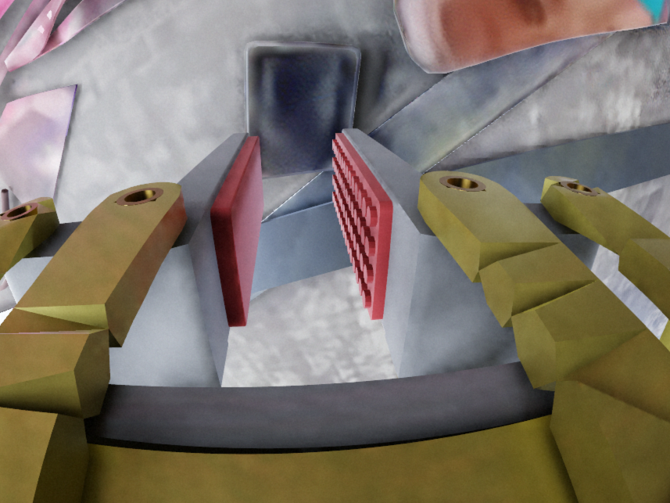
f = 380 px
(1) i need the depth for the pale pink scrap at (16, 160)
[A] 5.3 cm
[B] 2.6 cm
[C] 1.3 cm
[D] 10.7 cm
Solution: [D] 10.7 cm
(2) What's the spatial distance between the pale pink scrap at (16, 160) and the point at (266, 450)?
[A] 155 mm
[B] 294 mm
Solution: [A] 155 mm
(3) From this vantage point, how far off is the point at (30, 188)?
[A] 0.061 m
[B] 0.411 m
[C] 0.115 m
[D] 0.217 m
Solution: [C] 0.115 m
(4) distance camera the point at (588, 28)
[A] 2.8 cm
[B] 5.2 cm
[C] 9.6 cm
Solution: [C] 9.6 cm
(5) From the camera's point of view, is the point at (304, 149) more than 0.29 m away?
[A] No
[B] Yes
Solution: [A] No
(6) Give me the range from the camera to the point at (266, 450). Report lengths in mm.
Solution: 20 mm
